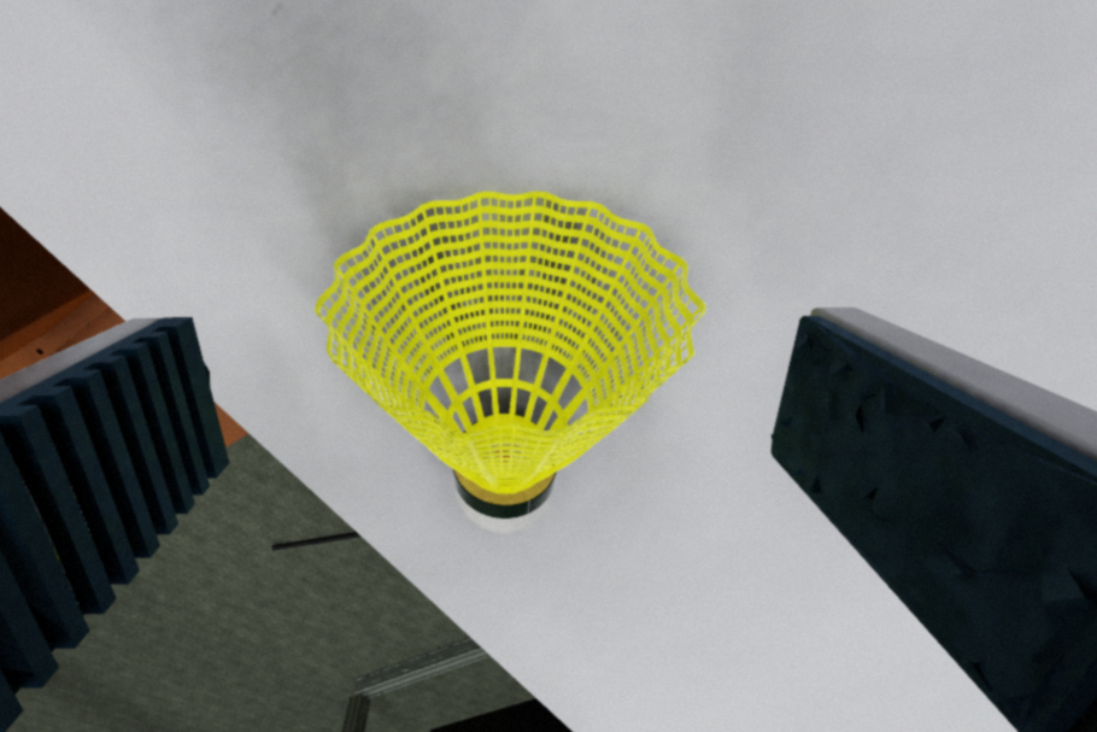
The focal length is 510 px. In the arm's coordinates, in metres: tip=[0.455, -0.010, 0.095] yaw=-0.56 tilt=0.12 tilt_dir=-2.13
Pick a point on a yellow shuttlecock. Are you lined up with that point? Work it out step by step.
Yellow shuttlecock: pixel (503, 501)
Going straight down, the gripper lands at: (491, 270)
Error right in the picture ≈ 0.001 m
Error up in the picture ≈ -0.047 m
Picture right, in the arm's axes = (cos(yaw), sin(yaw)) = (cos(-0.56), sin(-0.56)) = (0.847, -0.531)
Picture up, in the arm's axes = (-sin(yaw), cos(yaw)) = (0.531, 0.847)
Move = error right × picture right + error up × picture up = 0.001 × (0.847, -0.531) + (-0.047) × (0.531, 0.847) = (-0.024, -0.040) m
Target = tip + move = (0.455, -0.010) + (-0.024, -0.040) = (0.431, -0.050) m
Distance to move = √((-0.024)² + (-0.040)²) = 0.047 m
Lined up (within 0.02 m)? 0.047 ≥ 0.02, so no
